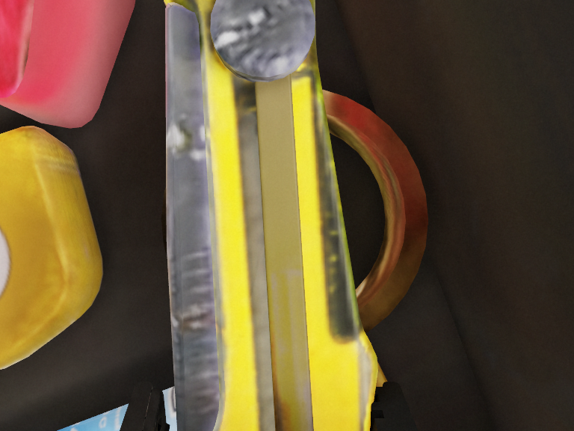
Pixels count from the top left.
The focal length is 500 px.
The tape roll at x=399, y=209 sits 16.3 centimeters from the camera.
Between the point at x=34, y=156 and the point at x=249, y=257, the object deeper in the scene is the point at x=34, y=156.
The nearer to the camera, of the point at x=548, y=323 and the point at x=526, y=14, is the point at x=526, y=14.
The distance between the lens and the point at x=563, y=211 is 10.1 centimeters.
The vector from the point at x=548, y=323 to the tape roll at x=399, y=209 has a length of 5.6 centimeters.
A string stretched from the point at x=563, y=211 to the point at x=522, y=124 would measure 1.9 centimeters.
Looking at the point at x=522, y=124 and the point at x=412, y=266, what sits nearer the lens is the point at x=522, y=124.
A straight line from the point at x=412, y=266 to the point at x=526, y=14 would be 8.4 centimeters long.
